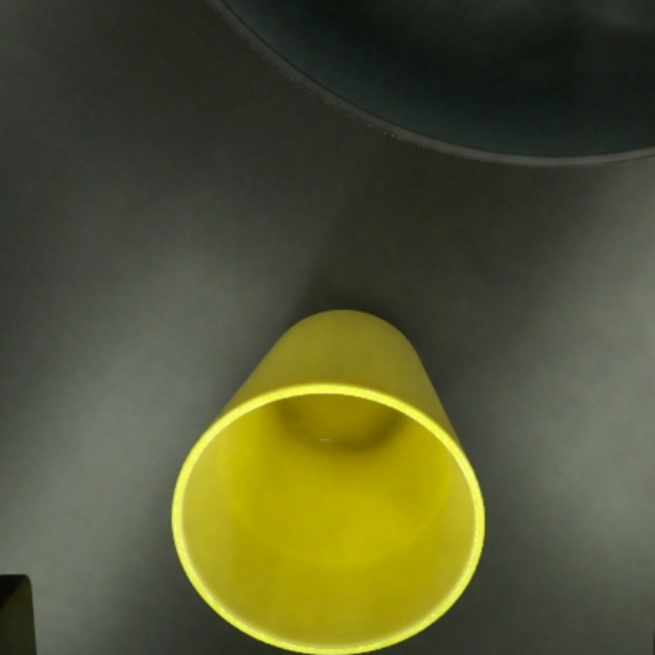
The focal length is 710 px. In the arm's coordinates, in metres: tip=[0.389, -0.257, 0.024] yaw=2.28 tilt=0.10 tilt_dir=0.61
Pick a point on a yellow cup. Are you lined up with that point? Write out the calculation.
Yellow cup: at (306, 464)
Where the gripper would land: (360, 381)
Error right in the picture ≈ -0.021 m
Error up in the picture ≈ -0.058 m
Picture right, in the arm's axes = (cos(yaw), sin(yaw)) = (cos(2.28), sin(2.28)) = (-0.651, 0.759)
Picture up, in the arm's axes = (-sin(yaw), cos(yaw)) = (-0.759, -0.651)
Move = error right · picture right + error up · picture up = -0.021 · (-0.651, 0.759) + (-0.058) · (-0.759, -0.651) = (0.058, 0.022) m
Goal = tip + move = (0.389, -0.257) + (0.058, 0.022) = (0.447, -0.235) m
Length of the move = √(0.058² + 0.022²) = 0.062 m
Lined up (within 0.02 m)? 0.062 ≥ 0.02, so no
